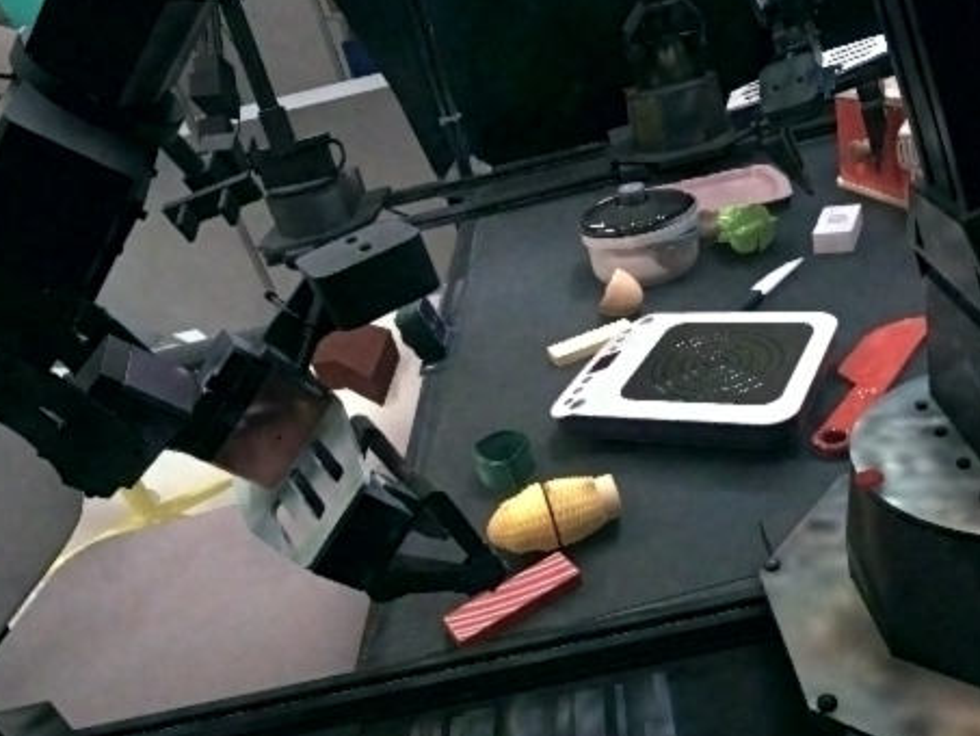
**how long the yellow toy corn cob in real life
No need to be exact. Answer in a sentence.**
It measures roughly 3 inches.

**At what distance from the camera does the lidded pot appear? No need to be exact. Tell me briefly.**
Estimated at 31 inches.

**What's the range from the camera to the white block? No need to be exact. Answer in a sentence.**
The camera is 31 inches from the white block.

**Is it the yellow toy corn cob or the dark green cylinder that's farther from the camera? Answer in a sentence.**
It would be the dark green cylinder.

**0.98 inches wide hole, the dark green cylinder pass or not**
No.

